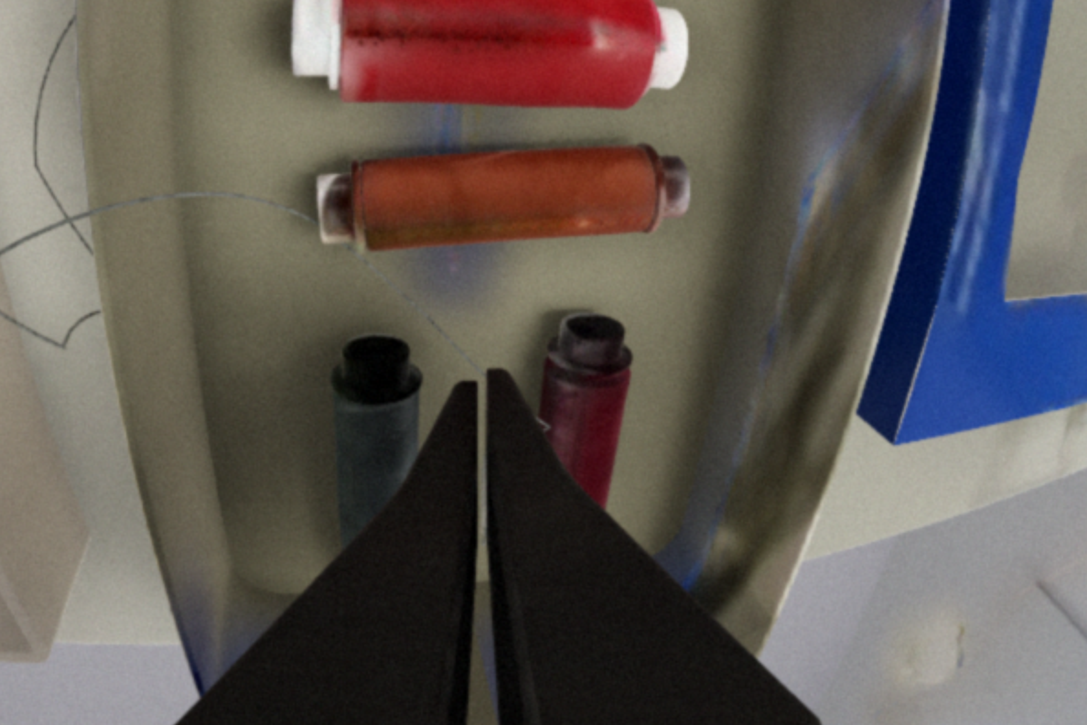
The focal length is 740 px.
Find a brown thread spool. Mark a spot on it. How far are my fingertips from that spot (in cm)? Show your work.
Where the fingertips would meet: pixel (481, 405), depth ≈ 11.5 cm
Brown thread spool: pixel (484, 200), depth ≈ 11.1 cm
Forward = object depth − fingertip depth = 11.1 − 11.5 = -0.4 cm
Right of the fingertips ≈ 0.0 cm
Down from the fingertips ≈ -3.2 cm
Distance = √(forward² + right² + down²) = √((-0.4)² + 0.0² + (-3.2)²) = 3.2 cm
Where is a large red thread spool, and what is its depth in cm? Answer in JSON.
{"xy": [485, 30], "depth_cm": 9.5}
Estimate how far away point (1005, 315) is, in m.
0.119
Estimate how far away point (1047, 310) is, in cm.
12.2
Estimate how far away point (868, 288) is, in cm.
10.3
